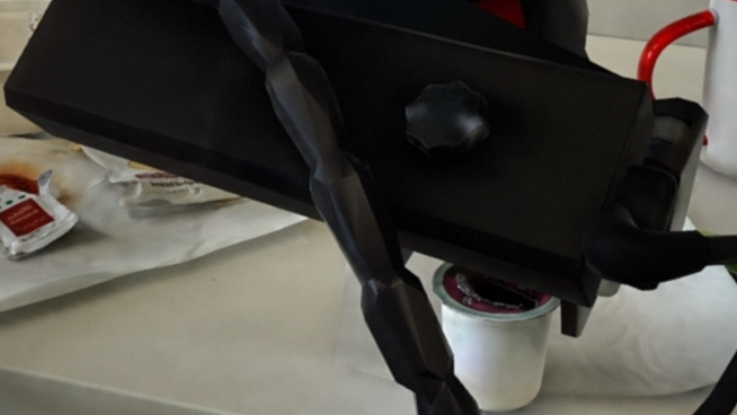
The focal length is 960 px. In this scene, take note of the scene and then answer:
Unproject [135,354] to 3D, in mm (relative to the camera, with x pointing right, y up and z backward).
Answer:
(-94, -60, -395)

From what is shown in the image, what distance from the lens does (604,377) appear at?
1.273 ft

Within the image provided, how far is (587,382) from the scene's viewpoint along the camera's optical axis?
38.4 cm

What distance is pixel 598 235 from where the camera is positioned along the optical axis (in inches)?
5.97

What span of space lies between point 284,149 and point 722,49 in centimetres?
43.8

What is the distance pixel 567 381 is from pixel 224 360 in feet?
0.455

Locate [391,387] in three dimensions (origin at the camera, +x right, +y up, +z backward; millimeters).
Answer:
(9, -71, -381)

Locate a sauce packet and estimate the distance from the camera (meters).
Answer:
(35, 220), 0.476 meters

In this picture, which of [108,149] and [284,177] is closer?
[284,177]

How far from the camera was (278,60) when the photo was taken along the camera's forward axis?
175 mm

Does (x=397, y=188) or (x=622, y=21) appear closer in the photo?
(x=397, y=188)

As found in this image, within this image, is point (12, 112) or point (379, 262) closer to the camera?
point (379, 262)

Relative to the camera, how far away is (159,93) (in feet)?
0.645

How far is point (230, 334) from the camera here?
41.0cm

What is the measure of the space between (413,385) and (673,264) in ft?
0.151

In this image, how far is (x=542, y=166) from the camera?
0.163 meters

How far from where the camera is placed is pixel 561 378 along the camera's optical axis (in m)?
0.387

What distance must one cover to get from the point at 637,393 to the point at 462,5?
23.6 centimetres
